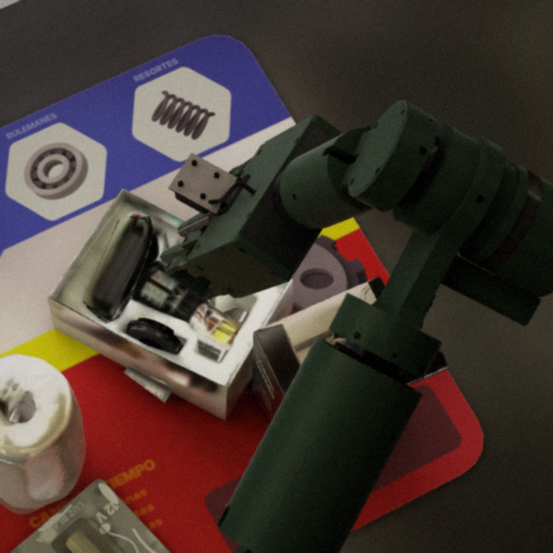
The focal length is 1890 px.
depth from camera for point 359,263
Point 359,263 sits about 1.36 m away.

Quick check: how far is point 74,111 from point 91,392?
I get 0.22 m.

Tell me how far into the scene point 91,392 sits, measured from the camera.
Looks like 1.31 m.

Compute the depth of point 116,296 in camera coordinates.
That's 1.29 m.

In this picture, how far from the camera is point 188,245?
Roughly 1.20 m from the viewpoint.

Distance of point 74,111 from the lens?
About 1.40 m.

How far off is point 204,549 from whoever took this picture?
Point 204,549 sits about 1.27 m away.

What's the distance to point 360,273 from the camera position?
Somewhere near 1.35 m.

